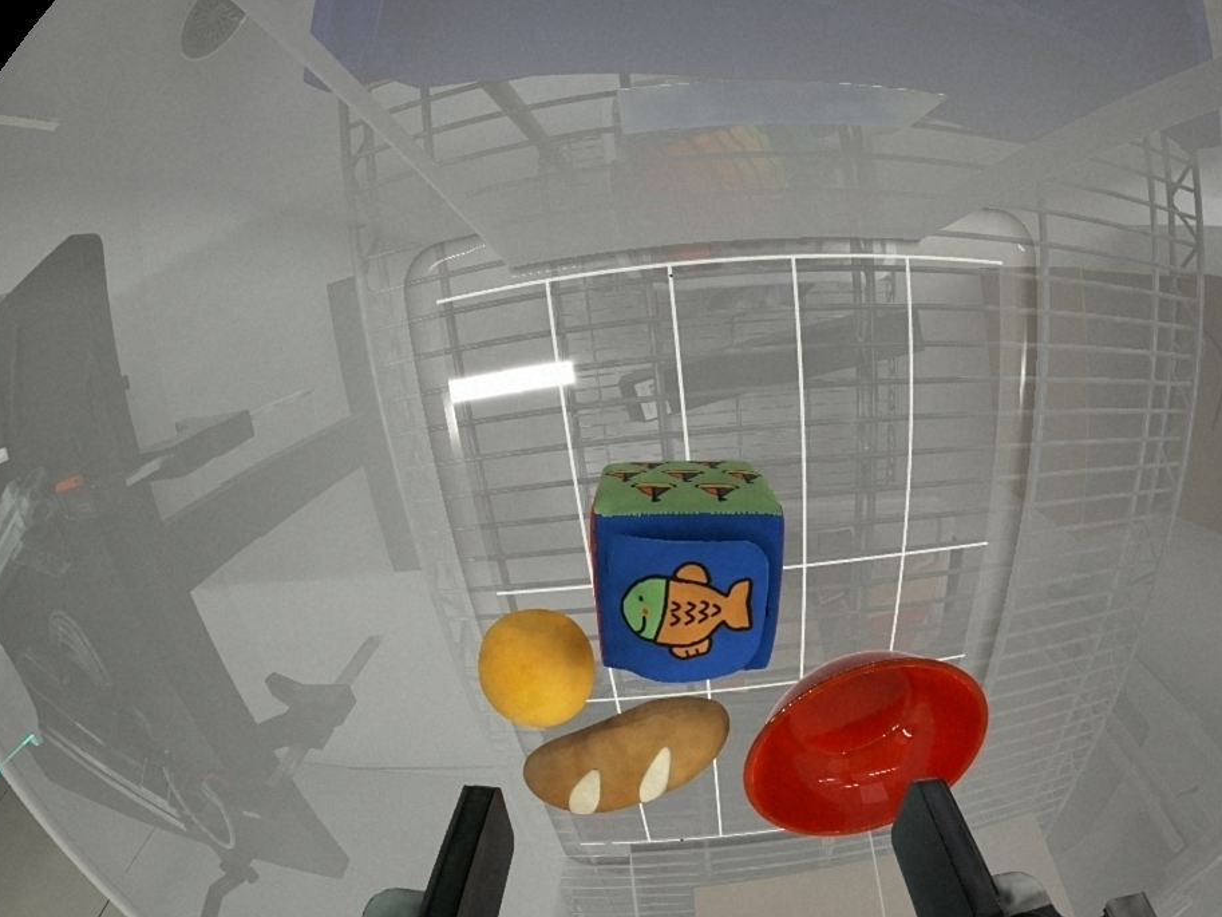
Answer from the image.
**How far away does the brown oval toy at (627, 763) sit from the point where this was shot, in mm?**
308 mm.

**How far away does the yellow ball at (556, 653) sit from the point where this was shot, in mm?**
277 mm.

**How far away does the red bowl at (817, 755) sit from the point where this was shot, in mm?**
368 mm.

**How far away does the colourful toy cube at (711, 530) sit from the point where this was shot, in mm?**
216 mm.

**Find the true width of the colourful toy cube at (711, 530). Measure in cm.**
7.7 cm.

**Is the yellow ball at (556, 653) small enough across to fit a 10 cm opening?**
Yes.

